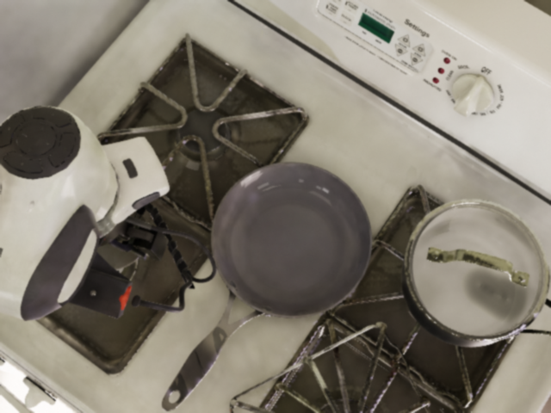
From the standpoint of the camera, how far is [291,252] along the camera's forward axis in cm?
104.0

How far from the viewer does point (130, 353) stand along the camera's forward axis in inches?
39.34

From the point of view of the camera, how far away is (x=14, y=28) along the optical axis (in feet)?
3.034

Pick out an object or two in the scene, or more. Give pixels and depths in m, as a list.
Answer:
- grate (395, 368): 0.969 m
- frying pan (298, 224): 1.051 m
- oven knob (468, 100): 0.870 m
- saucepan lid (469, 292): 0.898 m

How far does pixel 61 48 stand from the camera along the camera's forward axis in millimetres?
1045

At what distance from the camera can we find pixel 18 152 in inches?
24.75

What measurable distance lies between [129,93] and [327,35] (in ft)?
1.021

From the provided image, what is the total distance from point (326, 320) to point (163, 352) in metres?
0.214

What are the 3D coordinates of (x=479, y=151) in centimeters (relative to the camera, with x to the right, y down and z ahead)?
(27.8, -7.4, 106.1)

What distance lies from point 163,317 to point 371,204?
319 millimetres

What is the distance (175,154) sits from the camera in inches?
41.20

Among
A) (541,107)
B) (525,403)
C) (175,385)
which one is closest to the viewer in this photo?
(541,107)

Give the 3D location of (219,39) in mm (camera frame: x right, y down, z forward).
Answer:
(-81, -244, 1135)

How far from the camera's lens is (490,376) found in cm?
100.4

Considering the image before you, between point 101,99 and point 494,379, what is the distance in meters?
0.652

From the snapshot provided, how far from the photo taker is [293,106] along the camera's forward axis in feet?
3.621

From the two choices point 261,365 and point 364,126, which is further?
point 364,126

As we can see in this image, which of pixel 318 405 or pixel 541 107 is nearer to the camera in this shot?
pixel 541 107
